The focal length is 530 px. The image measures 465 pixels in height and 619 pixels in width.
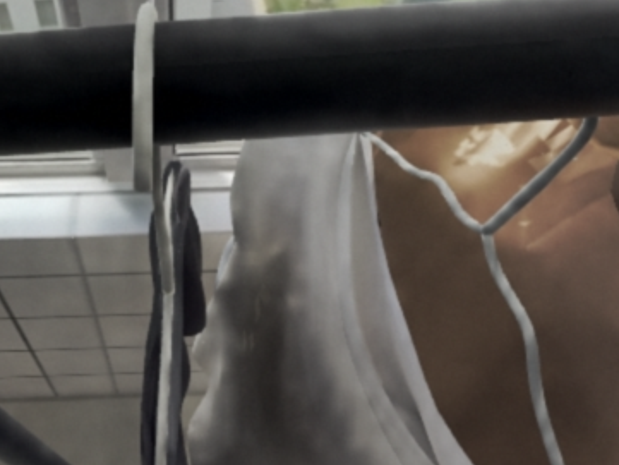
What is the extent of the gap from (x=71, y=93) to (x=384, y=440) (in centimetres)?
21.4

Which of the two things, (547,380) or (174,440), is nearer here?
(174,440)

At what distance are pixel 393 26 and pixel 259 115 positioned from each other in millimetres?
26

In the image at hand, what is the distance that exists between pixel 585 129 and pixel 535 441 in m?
0.221

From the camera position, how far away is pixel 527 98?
10.1cm

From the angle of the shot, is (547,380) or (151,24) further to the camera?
(547,380)

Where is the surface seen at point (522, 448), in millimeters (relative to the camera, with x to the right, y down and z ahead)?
(106, 115, 332)

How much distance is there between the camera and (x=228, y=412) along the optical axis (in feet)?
1.740

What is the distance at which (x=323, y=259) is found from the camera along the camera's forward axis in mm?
296

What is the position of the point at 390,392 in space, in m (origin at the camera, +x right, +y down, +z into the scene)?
(0.037, 0.084, 0.307)

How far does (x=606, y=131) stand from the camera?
30.1 cm

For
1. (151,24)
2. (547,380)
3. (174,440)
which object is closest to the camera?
(151,24)

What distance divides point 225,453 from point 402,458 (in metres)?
0.345

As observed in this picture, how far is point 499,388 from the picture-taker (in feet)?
1.108

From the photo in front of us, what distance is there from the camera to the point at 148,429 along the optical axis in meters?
0.223

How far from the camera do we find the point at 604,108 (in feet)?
0.352

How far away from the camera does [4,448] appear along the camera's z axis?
266 millimetres

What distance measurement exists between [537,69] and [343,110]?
0.104ft

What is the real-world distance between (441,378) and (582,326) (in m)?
0.134

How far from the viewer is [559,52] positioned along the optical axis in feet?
0.320

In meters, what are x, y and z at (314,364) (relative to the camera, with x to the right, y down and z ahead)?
(-0.002, 0.075, 0.321)

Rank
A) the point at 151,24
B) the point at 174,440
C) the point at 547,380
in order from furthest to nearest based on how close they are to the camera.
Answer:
the point at 547,380 → the point at 174,440 → the point at 151,24
